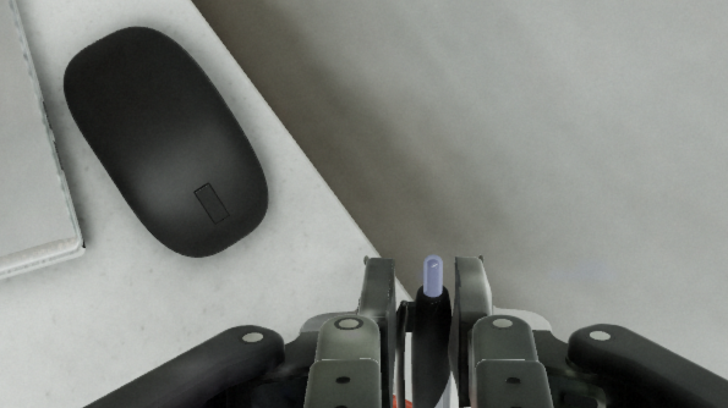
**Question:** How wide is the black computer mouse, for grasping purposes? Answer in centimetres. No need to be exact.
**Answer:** 6

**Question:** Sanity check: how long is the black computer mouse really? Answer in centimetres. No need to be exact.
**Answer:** 11

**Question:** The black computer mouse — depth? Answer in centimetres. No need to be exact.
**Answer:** 36

